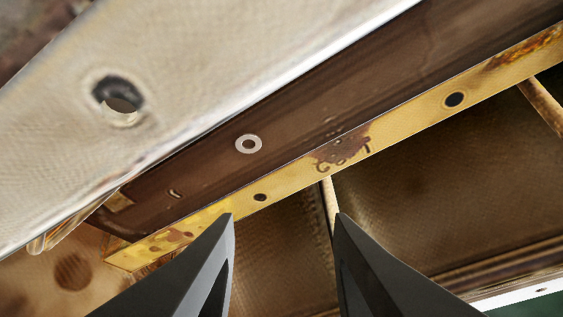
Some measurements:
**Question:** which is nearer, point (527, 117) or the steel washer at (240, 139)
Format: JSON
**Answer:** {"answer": "steel washer at (240, 139)"}

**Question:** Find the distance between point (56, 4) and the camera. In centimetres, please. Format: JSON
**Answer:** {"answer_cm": 12.3}

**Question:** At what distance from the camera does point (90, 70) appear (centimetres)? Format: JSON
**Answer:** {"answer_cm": 8.7}

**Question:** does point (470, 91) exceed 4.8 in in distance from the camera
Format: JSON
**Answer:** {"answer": true}

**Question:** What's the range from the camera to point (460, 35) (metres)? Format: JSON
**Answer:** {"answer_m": 0.248}

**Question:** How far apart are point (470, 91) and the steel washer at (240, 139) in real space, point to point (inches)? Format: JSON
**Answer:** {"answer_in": 7.8}

